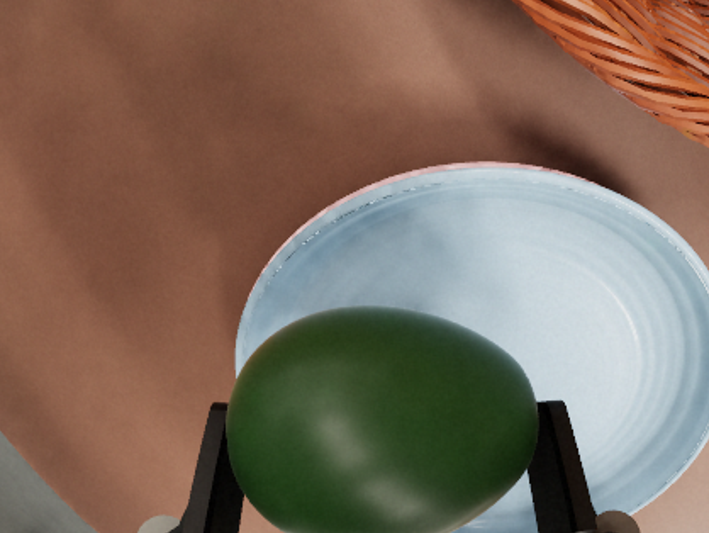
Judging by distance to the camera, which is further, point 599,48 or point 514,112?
point 514,112

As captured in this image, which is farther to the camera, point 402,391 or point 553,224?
point 553,224

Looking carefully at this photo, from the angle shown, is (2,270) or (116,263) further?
(2,270)

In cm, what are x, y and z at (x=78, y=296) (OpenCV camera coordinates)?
(-15.7, 1.7, 22.6)

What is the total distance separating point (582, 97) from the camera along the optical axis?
5.34 inches

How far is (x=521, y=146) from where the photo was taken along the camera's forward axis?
148mm

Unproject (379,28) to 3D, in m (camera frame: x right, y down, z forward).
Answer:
(0.008, -0.081, 0.141)

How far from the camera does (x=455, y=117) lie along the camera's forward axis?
14.9 centimetres

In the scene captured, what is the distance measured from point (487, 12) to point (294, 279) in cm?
11.6

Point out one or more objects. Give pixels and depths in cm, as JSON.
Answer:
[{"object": "green avocado", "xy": [426, 421], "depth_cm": 8.8}]

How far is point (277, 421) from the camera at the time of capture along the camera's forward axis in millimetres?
90

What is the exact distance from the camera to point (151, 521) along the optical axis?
0.089 metres

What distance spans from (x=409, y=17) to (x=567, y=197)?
7.9 cm

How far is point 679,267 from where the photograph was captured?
12.1 centimetres

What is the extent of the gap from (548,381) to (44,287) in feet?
0.901

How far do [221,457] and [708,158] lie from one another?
189 millimetres

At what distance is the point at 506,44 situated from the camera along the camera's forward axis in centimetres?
13.4

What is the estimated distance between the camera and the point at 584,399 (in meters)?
0.169
